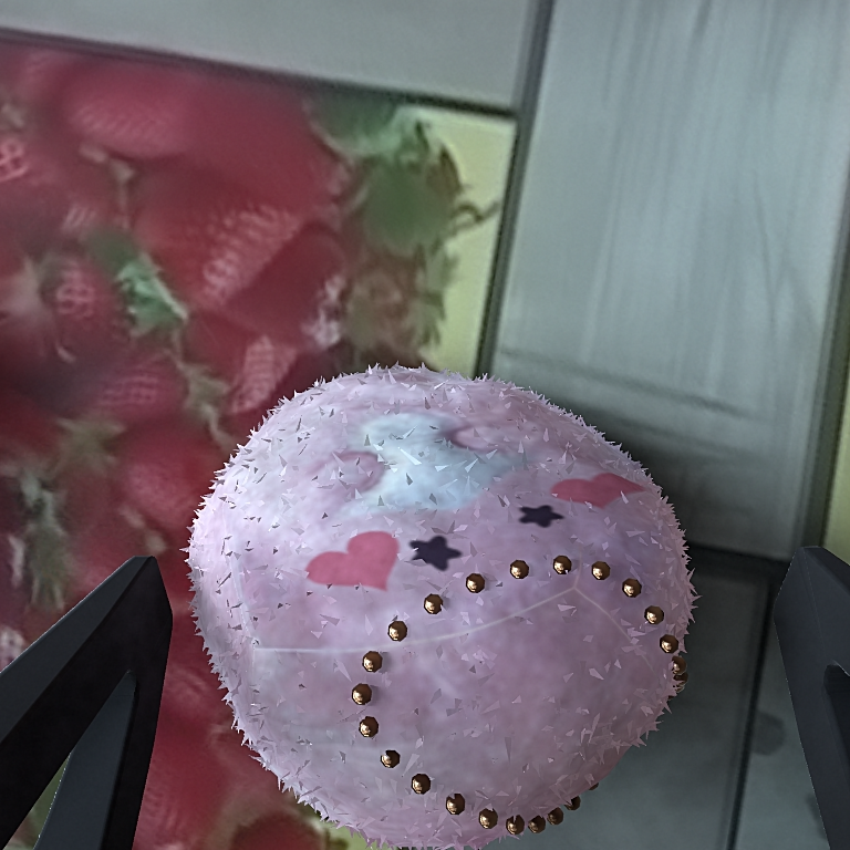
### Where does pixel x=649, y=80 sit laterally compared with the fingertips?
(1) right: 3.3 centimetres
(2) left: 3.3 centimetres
(1)

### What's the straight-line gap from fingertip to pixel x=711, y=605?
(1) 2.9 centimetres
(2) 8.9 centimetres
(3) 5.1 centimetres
(3)

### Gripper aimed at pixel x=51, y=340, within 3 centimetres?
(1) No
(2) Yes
(1)

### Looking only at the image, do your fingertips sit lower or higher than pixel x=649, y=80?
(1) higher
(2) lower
(2)

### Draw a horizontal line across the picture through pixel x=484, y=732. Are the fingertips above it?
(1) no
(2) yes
(2)

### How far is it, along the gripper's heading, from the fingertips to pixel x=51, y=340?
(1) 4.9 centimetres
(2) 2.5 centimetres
(1)

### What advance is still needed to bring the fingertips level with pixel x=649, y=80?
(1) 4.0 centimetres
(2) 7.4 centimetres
(2)

